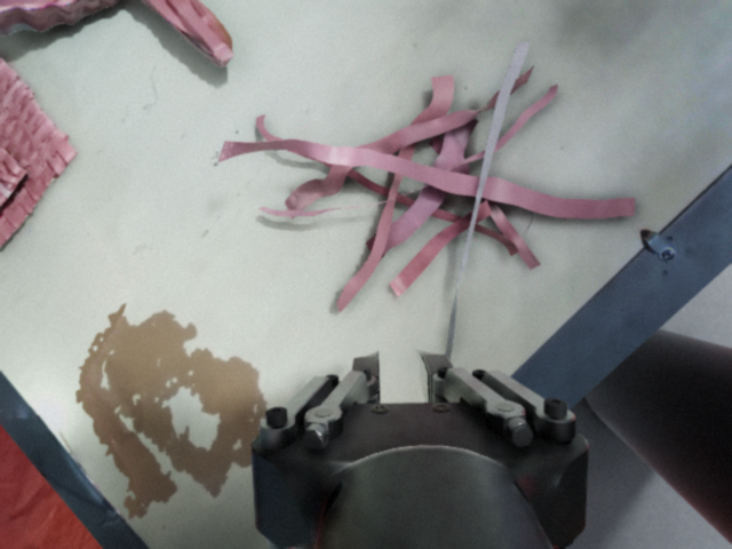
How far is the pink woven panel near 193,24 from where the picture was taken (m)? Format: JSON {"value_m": 0.29}
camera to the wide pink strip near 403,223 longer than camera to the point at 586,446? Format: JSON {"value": true}
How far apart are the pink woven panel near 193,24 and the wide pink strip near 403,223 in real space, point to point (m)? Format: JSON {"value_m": 0.19}
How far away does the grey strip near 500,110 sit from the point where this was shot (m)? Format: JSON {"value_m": 0.25}
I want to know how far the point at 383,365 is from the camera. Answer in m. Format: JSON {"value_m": 0.29}
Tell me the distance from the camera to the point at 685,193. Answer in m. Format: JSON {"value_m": 0.26}
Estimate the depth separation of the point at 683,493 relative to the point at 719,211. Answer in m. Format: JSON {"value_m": 0.05}
